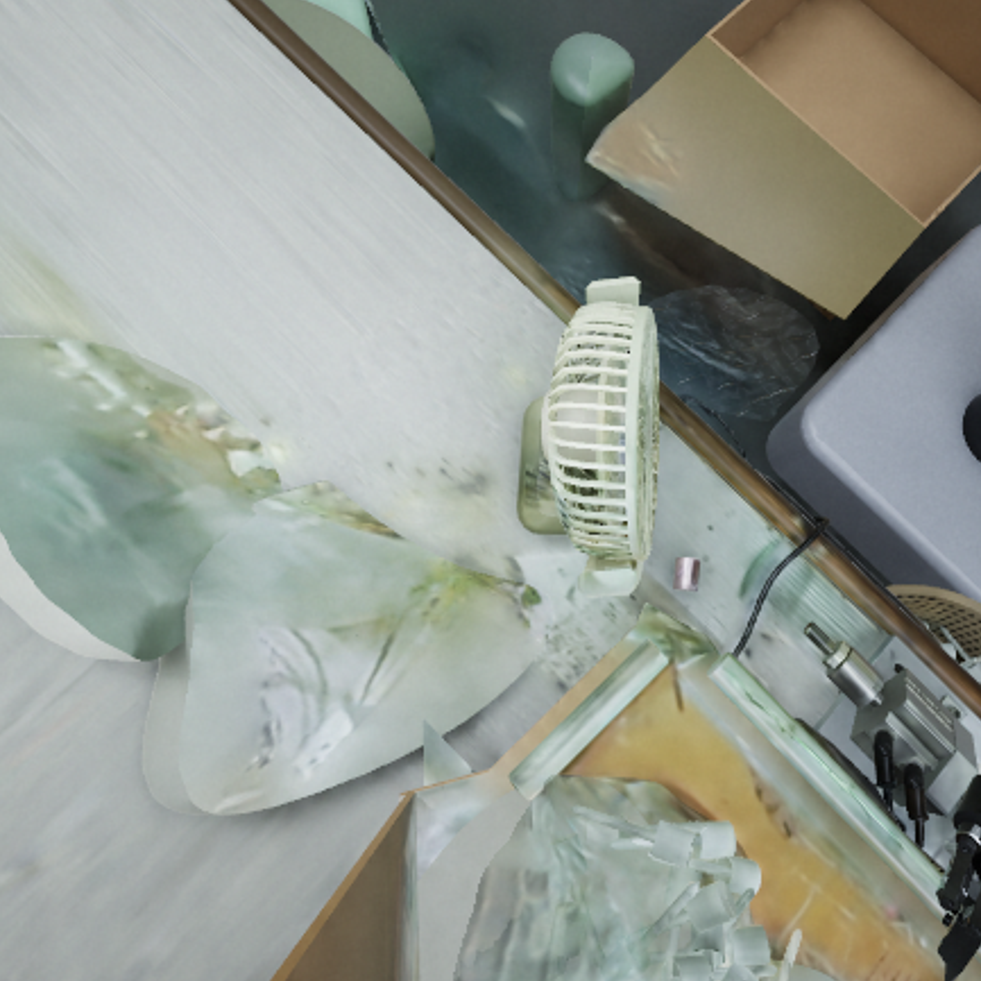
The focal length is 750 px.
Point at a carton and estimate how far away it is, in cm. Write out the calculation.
Location: (866, 53)
Opposite edges: (725, 17), (936, 214)
Size in the image = √((936 - 725)² + (214 - 17)²) = 289 px
Actual size ≈ 46.8 cm
Depth = focal length · actual size / size in the image = 750 · 46.8 / 289 = 121.5 cm
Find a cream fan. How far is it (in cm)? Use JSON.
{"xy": [601, 497], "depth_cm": 45.0}
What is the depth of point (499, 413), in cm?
63.3
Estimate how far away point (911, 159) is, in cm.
126.1
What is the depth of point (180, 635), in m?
0.543
